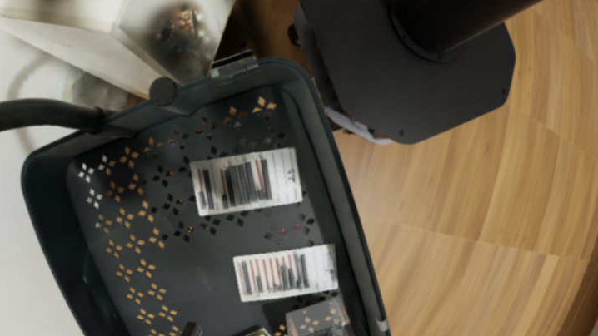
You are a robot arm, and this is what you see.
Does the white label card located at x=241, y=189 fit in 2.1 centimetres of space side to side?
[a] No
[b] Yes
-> a
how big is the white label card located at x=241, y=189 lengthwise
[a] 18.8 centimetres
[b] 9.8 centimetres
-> b
